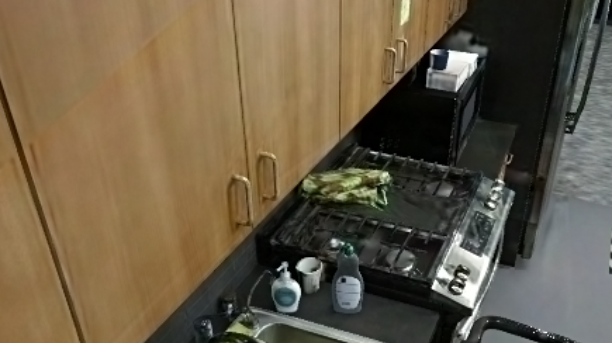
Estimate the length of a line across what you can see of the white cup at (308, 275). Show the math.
Physical span ≈ 11.2 cm
Opposite edges: (308, 257), (308, 293)
Span in the image = 293 − 257 = 36 px
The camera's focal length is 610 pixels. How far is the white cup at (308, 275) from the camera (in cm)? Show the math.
Depth = focal length × physical span / span in the image = 610 × 11.2 / 36 = 189.8 cm
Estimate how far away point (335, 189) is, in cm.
212.1
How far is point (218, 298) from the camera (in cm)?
178.9
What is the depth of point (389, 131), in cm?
254.9
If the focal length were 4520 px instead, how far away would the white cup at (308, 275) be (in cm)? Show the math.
Depth = focal length × physical span / span in the image = 4520 × 11.2 / 36 = 1406.2 cm
